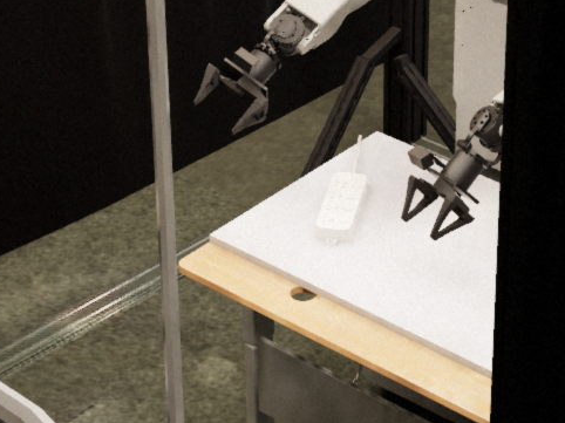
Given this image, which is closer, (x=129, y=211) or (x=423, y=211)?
(x=423, y=211)

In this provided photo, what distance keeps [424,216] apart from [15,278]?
4.397 ft

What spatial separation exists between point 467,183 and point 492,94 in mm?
515

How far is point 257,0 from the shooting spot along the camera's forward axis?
19.142ft

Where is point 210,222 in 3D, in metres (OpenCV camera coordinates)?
(-0.174, 0.025, 5.639)

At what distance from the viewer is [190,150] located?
5.851 metres

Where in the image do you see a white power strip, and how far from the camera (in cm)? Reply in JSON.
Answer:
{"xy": [348, 190], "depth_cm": 448.4}

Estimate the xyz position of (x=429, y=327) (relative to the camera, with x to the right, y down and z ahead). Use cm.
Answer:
(26.1, 20.6, 415.2)

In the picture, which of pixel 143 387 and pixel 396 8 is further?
pixel 396 8

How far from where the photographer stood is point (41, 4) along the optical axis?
5367 mm

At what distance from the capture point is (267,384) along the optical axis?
4615 millimetres

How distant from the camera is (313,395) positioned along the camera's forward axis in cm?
453.0

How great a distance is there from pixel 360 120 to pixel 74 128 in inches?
33.33

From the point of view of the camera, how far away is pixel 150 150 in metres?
5.750

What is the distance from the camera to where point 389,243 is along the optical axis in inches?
172.57

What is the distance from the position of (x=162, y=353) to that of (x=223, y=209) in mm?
605

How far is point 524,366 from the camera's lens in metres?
2.431

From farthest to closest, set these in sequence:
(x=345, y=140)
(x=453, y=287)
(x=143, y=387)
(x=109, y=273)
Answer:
1. (x=345, y=140)
2. (x=109, y=273)
3. (x=143, y=387)
4. (x=453, y=287)
